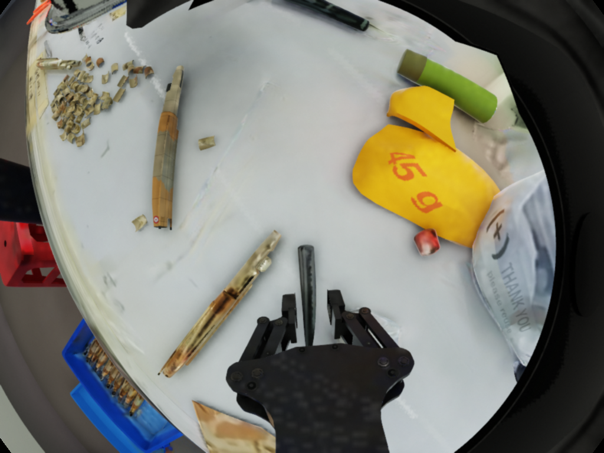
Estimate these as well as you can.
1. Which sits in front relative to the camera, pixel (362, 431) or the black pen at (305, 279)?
pixel (362, 431)
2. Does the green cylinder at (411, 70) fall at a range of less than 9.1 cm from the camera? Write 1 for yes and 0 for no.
0
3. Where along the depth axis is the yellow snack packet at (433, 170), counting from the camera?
18.4 cm
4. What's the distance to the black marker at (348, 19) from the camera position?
20.8 cm
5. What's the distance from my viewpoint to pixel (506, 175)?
21.1 cm
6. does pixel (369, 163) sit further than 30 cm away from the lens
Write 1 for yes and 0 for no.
0
